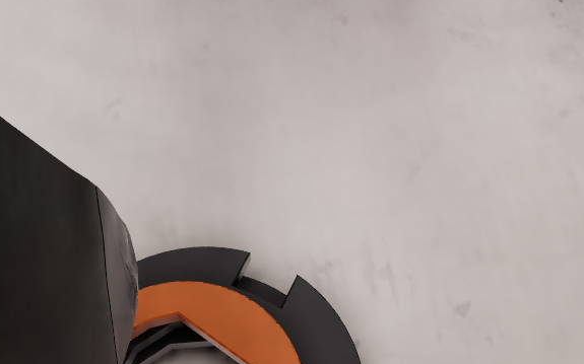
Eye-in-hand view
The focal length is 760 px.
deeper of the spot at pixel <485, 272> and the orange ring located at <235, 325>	The spot at pixel <485, 272>
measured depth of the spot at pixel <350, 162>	188 millimeters
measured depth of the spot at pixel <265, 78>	197 millimeters
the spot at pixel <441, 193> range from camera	186 millimeters
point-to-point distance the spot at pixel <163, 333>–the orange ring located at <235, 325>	18 millimeters
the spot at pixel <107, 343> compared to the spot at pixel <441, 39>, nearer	The spot at pixel <107, 343>
